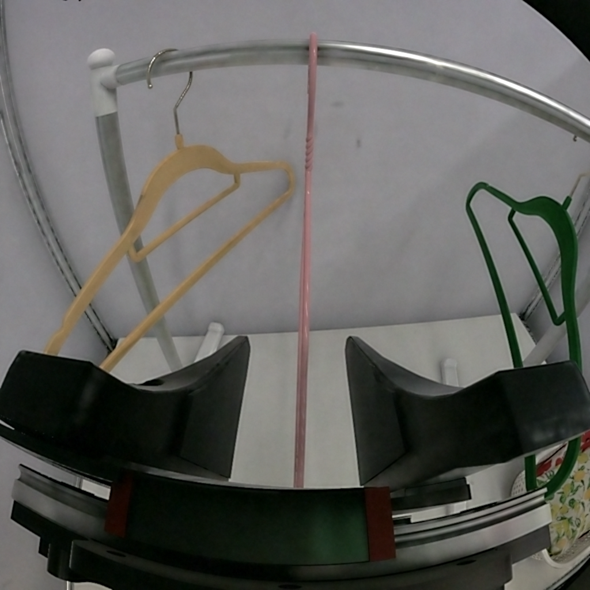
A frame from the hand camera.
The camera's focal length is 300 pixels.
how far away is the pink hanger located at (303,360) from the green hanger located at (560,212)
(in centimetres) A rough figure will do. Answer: Looks like 25cm.
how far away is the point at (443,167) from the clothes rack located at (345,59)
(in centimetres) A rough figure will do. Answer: Looks like 38cm.
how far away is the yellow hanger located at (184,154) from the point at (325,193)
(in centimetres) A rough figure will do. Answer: Looks like 29cm.
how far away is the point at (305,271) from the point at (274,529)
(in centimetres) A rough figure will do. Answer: Looks like 17cm.
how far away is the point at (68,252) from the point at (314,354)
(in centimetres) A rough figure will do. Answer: Looks like 57cm.
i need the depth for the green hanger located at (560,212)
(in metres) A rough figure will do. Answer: About 0.18m from the camera.
